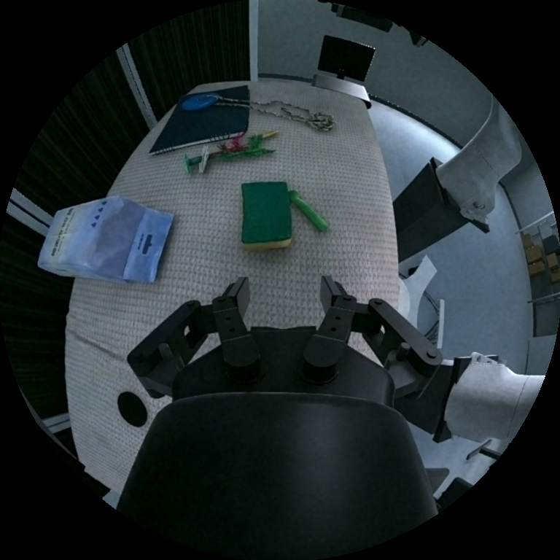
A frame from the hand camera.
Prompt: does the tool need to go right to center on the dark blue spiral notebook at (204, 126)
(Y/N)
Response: N

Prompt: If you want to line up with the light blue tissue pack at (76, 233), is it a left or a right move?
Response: left

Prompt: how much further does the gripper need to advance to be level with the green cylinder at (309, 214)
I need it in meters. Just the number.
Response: 0.137

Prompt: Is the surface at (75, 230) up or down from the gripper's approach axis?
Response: up

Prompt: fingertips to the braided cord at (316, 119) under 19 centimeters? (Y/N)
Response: N

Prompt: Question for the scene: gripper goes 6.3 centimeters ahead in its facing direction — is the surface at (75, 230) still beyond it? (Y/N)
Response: N

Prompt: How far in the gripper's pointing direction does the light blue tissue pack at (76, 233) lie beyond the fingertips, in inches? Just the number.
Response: 1.1

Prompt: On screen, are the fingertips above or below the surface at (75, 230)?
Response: below

